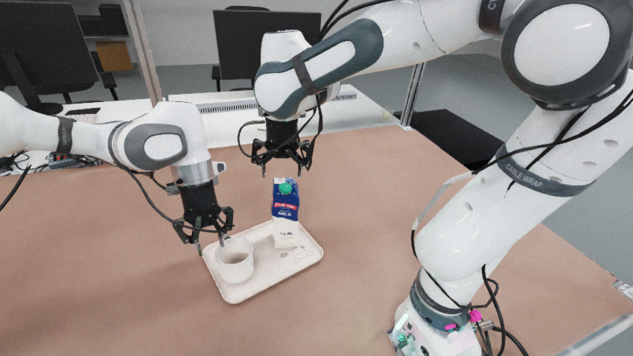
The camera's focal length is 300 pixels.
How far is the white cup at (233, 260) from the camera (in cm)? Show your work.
Real span: about 12.1 cm
Edge pixels: (233, 237), (233, 283)
Apparent span = 283 - 237 = 46 px
Distance = focal length * real span / apparent span = 300 * 12.1 / 46 = 78.9 cm
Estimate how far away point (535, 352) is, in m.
0.719
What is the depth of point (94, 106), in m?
1.616
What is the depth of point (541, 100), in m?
0.319
